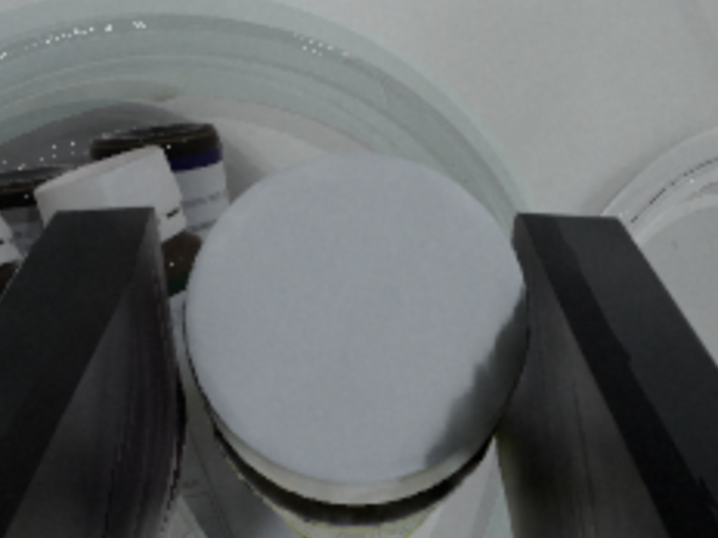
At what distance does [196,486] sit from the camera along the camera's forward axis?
0.495 feet

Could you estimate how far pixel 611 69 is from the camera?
0.231 meters

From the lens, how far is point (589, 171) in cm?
23.4

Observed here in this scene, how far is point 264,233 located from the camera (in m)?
0.058

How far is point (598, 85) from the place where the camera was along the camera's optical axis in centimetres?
23.0

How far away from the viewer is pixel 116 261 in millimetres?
56

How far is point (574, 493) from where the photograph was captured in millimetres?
53

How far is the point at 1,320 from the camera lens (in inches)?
1.95

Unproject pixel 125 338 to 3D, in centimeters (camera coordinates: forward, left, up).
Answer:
(5.2, 1.3, -0.4)

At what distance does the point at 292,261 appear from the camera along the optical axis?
57mm
